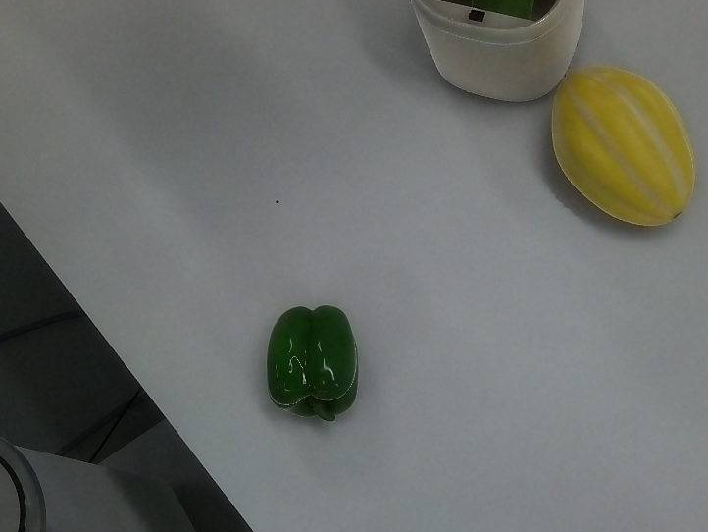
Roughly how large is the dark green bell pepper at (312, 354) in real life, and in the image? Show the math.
Actual size ~ 8.7 cm
Edges: (312, 310), (312, 416)
Size in pixels = 416 - 310 = 106 px
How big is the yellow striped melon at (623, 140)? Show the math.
Actual size ~ 11.7 cm
Edges: (623, 69), (623, 220)
Size in pixels = 220 - 69 = 151 px
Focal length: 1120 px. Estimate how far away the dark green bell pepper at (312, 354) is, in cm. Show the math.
Distance = focal length * actual size / size in pixels = 1120 * 8.7 / 106 = 91.9 cm
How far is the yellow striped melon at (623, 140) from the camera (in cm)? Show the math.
Distance = focal length * actual size / size in pixels = 1120 * 11.7 / 151 = 86.8 cm
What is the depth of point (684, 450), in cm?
87.7
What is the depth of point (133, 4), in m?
1.074
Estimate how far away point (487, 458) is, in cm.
90.7
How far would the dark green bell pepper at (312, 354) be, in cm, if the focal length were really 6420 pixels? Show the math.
Distance = focal length * actual size / size in pixels = 6420 * 8.7 / 106 = 526.9 cm
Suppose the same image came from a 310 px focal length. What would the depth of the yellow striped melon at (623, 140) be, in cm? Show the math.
Distance = focal length * actual size / size in pixels = 310 * 11.7 / 151 = 24.0 cm
